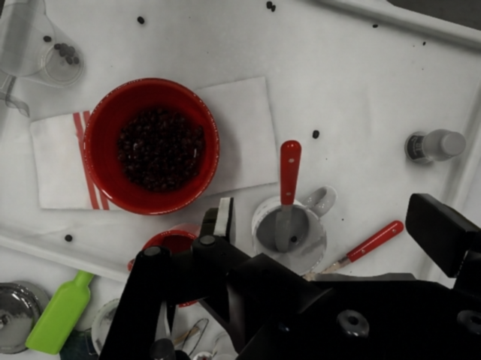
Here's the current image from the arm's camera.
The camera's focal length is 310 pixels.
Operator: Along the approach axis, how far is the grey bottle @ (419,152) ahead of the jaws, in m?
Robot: 0.235 m
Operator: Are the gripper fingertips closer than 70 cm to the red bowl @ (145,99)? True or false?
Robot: true
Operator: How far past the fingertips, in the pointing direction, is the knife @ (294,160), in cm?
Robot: 9.9 cm
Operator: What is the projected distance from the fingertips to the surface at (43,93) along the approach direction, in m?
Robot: 0.288 m
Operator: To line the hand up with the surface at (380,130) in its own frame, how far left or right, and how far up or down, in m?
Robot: 0.143 m right / 0.018 m down
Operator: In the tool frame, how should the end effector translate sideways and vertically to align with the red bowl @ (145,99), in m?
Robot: 0.168 m left / 0.024 m up
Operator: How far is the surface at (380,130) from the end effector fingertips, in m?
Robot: 0.306 m
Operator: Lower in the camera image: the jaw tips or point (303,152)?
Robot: the jaw tips
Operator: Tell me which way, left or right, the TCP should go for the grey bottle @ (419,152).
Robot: right
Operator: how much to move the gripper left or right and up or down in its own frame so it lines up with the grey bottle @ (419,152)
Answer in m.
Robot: 0.182 m right / 0.039 m down
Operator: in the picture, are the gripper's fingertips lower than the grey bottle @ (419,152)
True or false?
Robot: true
